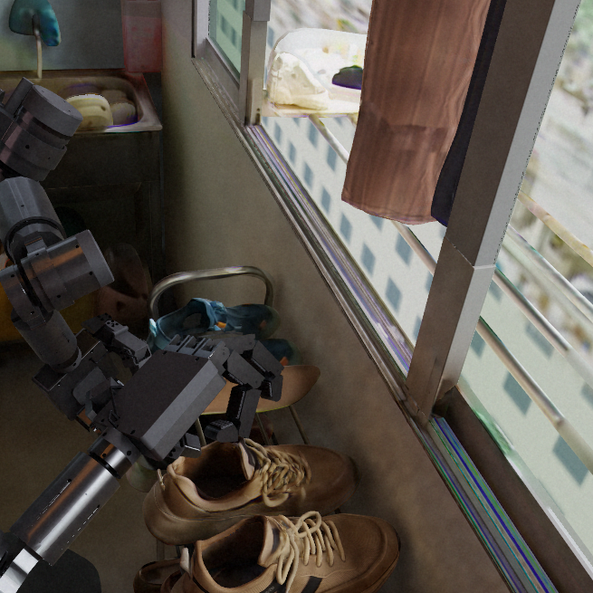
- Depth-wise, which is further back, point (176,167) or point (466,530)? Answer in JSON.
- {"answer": "point (176,167)"}
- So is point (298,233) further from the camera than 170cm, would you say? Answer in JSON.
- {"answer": false}
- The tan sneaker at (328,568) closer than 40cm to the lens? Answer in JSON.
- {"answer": false}
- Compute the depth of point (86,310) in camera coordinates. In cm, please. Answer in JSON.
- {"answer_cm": 216.9}
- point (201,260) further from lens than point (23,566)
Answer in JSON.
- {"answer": true}
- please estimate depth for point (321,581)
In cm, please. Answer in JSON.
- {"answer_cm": 80.2}
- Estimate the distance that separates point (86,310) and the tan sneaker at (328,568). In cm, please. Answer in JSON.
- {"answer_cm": 155.5}
